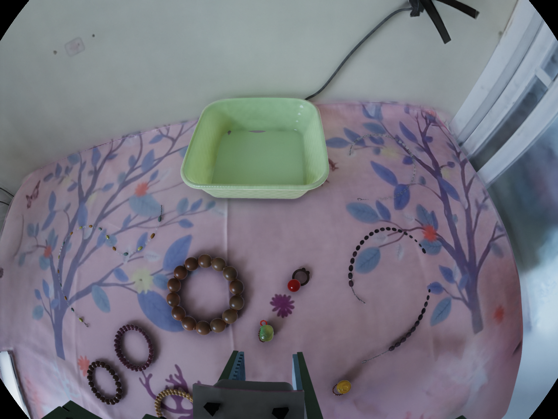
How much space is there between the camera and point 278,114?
1.099ft

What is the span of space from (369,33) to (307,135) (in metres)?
0.193

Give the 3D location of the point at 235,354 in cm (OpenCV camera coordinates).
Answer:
(-2.8, 9.4, 12.3)

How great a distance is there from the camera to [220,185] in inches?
9.17

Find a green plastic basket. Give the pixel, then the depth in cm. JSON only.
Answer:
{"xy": [268, 172], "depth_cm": 30.9}

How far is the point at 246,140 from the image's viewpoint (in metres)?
0.341

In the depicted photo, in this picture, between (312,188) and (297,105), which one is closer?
(312,188)

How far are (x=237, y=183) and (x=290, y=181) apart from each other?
0.072 m

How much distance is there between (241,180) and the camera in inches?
11.90

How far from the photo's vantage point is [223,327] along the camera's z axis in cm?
20.7

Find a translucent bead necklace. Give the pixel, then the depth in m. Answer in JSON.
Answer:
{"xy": [401, 193], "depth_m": 0.295}

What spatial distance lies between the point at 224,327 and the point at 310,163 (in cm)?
22.9

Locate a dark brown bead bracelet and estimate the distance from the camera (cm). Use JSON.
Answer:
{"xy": [90, 366], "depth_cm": 16.6}

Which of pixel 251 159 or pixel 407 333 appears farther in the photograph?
pixel 251 159

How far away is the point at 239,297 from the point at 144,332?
0.126 m

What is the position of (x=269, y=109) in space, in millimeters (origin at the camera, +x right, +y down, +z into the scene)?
(-15, -158, 330)

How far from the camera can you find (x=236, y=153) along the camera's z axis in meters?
0.327

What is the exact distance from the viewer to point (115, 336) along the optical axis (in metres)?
0.191

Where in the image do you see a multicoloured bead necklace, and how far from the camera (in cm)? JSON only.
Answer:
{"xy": [133, 251], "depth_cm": 24.9}

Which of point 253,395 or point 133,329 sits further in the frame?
point 133,329

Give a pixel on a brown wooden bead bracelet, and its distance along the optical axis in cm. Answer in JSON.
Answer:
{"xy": [188, 325], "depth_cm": 20.2}

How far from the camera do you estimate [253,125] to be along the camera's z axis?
34.8cm

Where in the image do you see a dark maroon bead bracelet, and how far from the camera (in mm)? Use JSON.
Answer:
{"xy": [145, 365], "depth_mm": 180}
